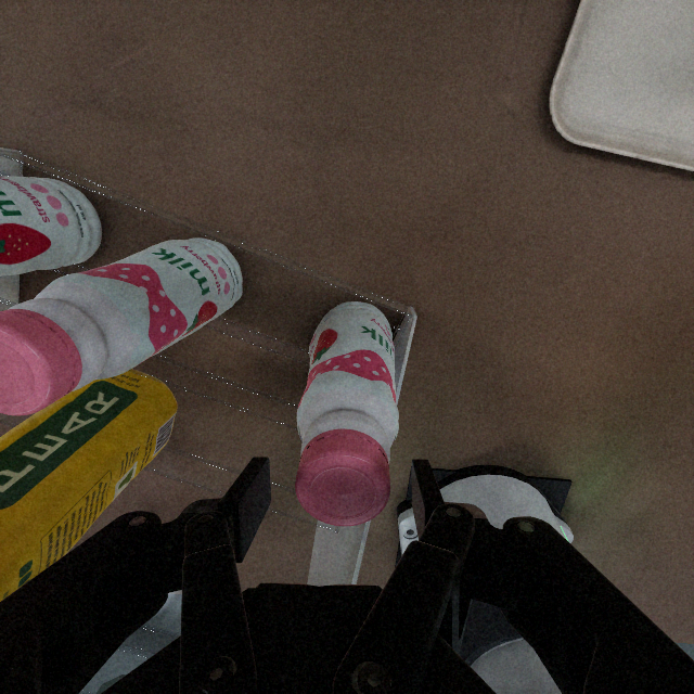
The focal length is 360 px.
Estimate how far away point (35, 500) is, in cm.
15.3
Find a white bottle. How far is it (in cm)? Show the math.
Position in the image: (341, 349)
Endpoints: (308, 376), (395, 384)
Size in the image = √((395 - 308)² + (384 - 376)²) = 87 px
Actual size ≈ 5.4 cm
Distance = focal length × actual size / size in the image = 360 × 5.4 / 87 = 22.3 cm
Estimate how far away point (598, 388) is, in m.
0.34
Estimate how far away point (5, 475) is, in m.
0.16
